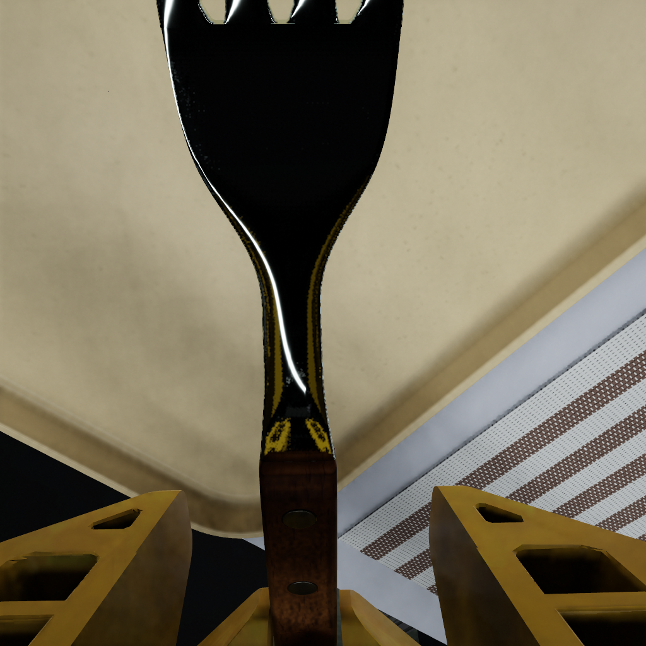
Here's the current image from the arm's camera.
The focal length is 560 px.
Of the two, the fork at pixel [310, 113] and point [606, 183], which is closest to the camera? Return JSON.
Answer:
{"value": "fork at pixel [310, 113]"}
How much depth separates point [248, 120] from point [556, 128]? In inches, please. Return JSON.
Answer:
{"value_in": 4}
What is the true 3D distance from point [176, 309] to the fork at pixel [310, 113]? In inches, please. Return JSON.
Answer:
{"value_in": 5}
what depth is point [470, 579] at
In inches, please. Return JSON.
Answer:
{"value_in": 3}
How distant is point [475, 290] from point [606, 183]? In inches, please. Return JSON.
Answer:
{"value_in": 2}
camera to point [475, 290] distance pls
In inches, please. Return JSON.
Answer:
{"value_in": 7}
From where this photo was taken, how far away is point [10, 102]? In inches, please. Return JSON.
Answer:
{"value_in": 6}
